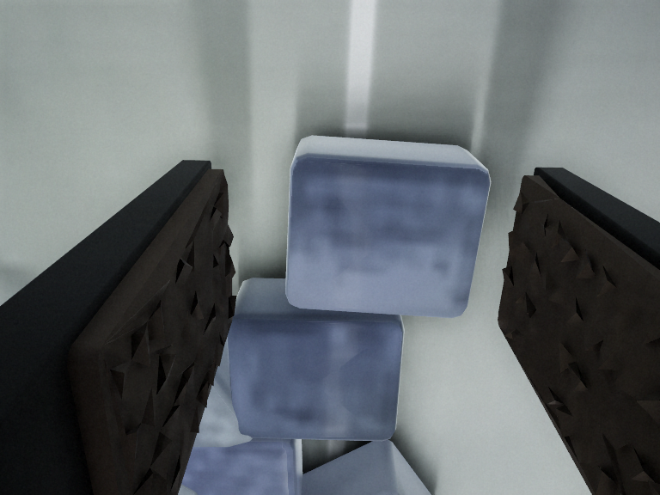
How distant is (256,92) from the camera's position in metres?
0.094

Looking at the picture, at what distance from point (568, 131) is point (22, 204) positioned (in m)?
0.104

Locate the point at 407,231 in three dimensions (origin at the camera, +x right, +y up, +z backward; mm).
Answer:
(13, 3, -85)

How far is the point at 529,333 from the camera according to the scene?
7.0 centimetres

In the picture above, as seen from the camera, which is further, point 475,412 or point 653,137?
point 475,412

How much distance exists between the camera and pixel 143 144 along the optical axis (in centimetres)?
9.8

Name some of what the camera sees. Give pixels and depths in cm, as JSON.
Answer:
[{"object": "blue-grey block", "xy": [355, 237], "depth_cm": 8.6}]

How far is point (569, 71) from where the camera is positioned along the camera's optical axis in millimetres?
92

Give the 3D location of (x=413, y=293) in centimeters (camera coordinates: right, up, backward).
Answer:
(1.4, -0.8, -9.0)

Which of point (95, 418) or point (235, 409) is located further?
point (235, 409)

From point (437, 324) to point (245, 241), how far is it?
0.144 ft

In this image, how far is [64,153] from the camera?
3.89 inches

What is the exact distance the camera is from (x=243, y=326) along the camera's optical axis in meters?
0.093

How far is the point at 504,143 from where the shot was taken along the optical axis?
9.7 centimetres

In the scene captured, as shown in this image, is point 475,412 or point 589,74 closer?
point 589,74

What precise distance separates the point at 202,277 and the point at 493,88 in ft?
0.207

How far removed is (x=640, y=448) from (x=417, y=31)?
0.071 metres

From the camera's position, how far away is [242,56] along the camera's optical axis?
3.62 inches
